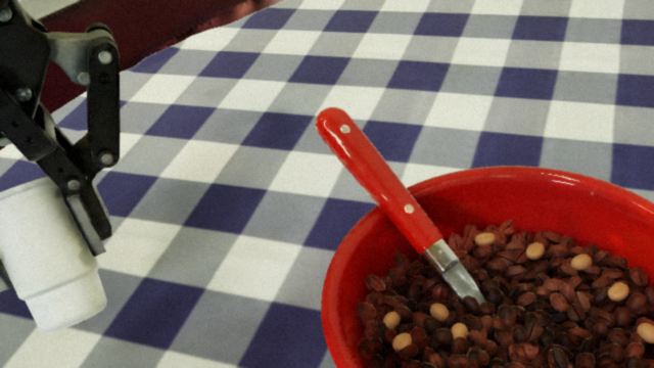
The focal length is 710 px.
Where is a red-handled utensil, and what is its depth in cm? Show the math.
Position in the image: (361, 151)
Endpoints: (322, 110), (471, 296)
Size in the image = √((471 - 322)² + (296 - 110)²) = 238 px
Physical size ≈ 11.4 cm
Distance = focal length × physical size / size in the image = 710 × 11.4 / 238 = 34.0 cm
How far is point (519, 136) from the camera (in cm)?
46.5
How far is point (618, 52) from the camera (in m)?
0.53
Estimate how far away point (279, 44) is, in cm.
61.6
